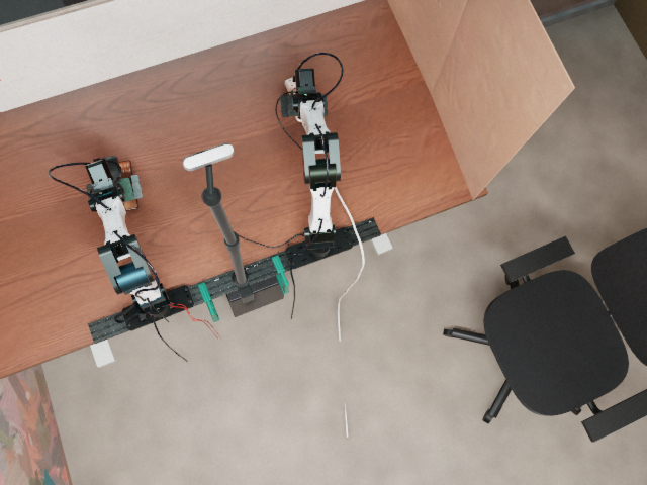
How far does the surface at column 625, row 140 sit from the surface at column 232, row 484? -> 2.33 m.
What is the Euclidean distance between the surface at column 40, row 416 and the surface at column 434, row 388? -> 1.52 m.
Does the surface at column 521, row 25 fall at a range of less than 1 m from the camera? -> Nope.
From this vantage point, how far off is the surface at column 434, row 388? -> 2.69 m.
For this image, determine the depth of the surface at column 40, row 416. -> 2.39 m.
